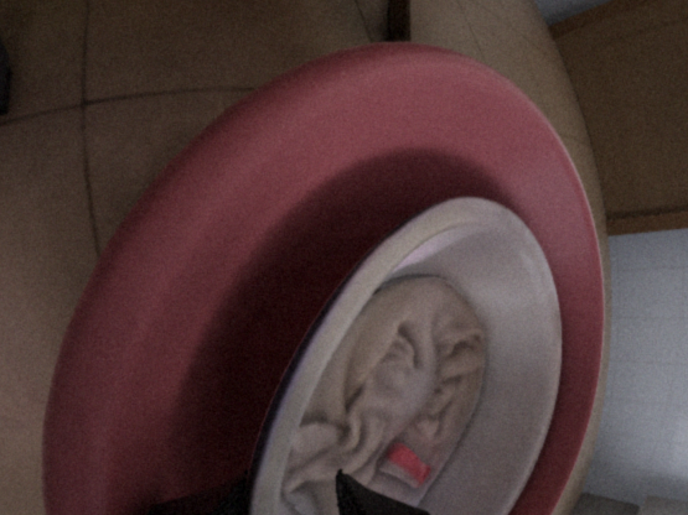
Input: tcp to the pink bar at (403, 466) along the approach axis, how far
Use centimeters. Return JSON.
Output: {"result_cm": 12.3}
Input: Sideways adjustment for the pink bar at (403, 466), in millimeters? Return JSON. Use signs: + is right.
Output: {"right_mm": 99}
